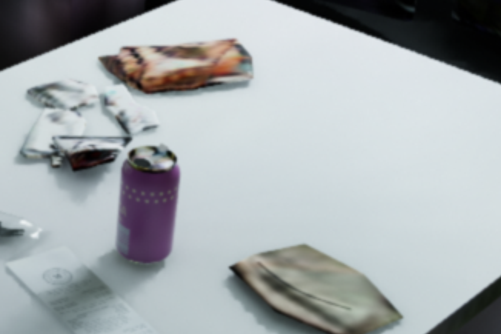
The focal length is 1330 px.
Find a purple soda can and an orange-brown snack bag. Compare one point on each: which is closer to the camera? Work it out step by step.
Purple soda can: at (160, 187), depth ≈ 143.4 cm
Orange-brown snack bag: at (185, 71), depth ≈ 187.8 cm
Depths: 143.4 < 187.8
Closer to the camera: purple soda can
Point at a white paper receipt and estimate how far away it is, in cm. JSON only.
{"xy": [88, 314], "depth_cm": 140.8}
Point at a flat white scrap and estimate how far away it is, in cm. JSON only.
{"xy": [42, 142], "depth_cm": 171.0}
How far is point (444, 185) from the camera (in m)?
1.679
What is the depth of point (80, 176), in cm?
165.8
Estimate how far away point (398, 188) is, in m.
1.667
